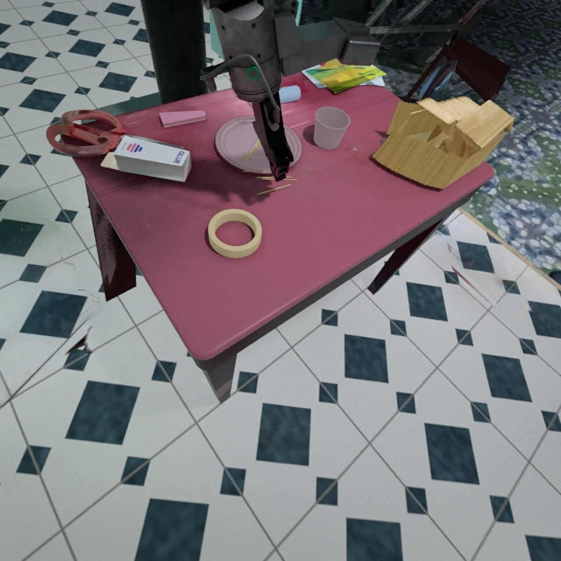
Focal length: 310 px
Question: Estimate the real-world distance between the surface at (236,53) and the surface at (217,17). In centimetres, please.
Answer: They're about 3.0 cm apart.

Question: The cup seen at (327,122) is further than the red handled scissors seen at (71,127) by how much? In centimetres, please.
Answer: Looks like 9.8 cm.

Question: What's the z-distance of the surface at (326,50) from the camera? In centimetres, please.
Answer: Roughly 33.4 cm.

